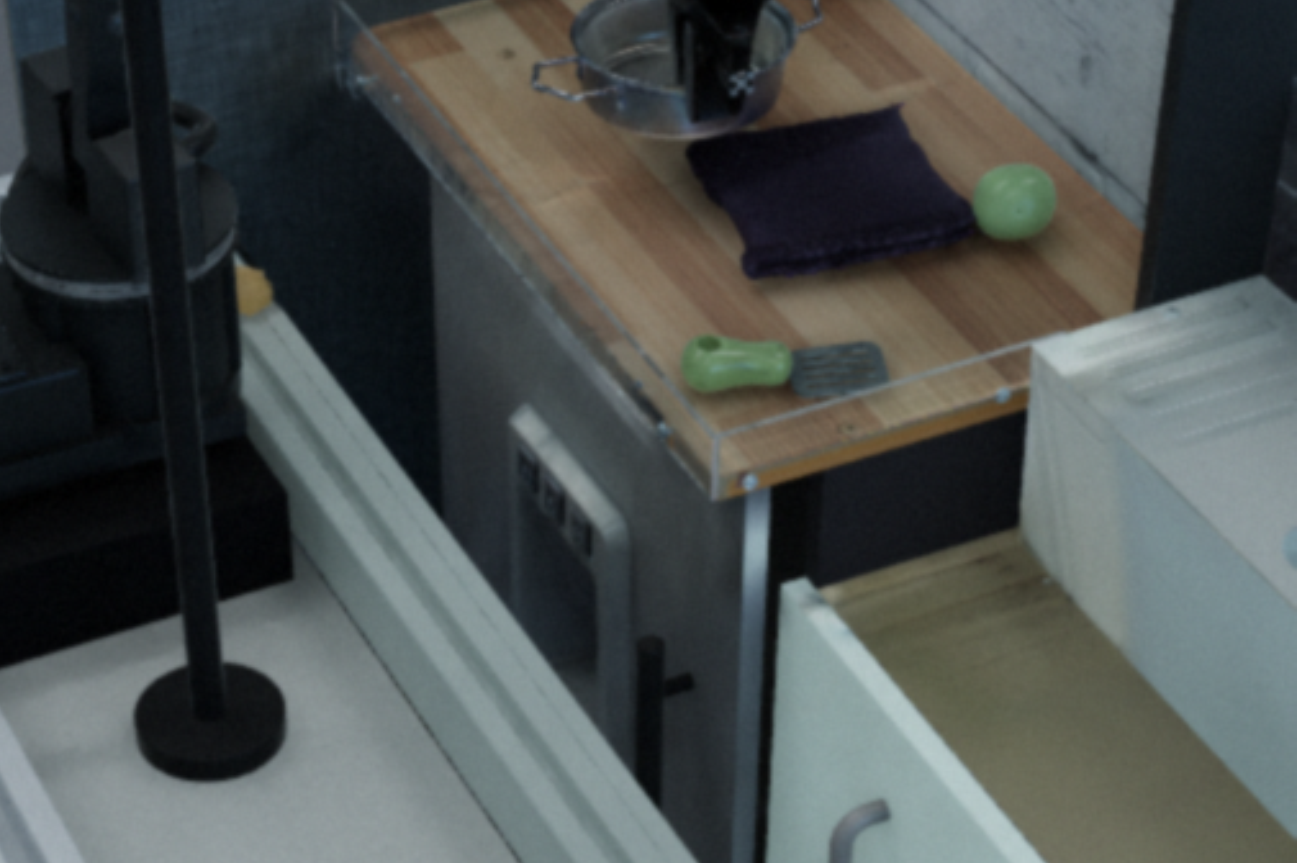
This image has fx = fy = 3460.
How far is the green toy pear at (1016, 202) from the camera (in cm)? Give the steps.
Actual size ≈ 3.4 cm
Edges: (973, 202), (1054, 202)
Size in the image = 1054 - 973 = 81 px
Distance = focal length * actual size / size in the image = 3460 * 3.4 / 81 = 145.2 cm
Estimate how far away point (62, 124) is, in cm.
137.0
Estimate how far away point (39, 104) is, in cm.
137.5
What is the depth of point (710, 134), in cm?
149.8
